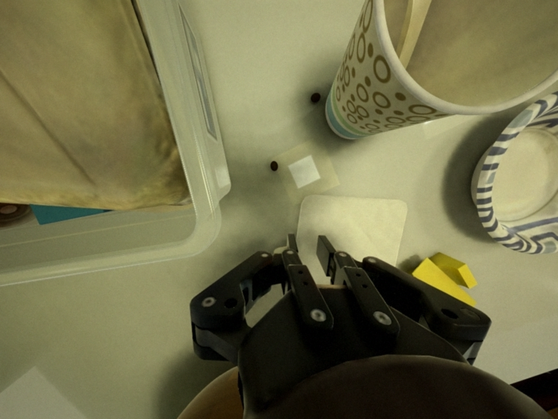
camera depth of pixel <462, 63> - 103 mm
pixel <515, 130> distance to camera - 141 mm
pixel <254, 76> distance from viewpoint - 165 mm
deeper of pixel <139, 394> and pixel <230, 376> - Pixel <139, 394>
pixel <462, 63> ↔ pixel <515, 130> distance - 98 mm
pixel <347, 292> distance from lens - 87 mm
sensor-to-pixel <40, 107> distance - 62 mm
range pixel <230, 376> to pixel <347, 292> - 177 mm
